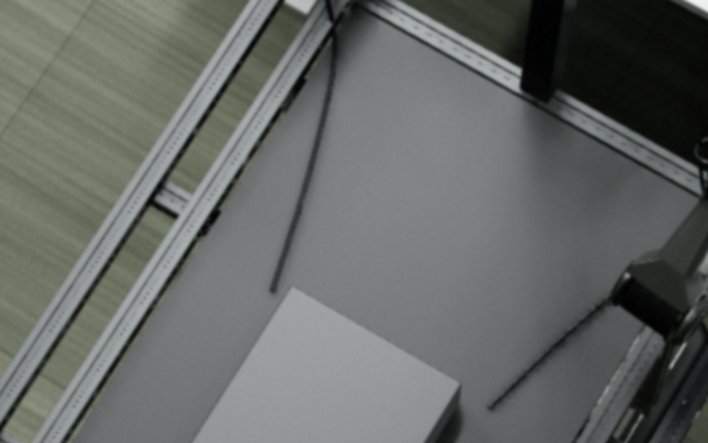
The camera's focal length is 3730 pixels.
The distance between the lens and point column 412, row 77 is 4.5 m.
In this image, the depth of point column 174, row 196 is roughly 4.4 m.
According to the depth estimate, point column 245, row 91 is 5.3 m from the camera.
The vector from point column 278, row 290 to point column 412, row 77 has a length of 0.3 m.
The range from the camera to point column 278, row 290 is 4.4 m.
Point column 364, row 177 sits 4.4 m from the camera.
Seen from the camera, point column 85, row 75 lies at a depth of 5.3 m.
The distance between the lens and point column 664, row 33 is 5.3 m.
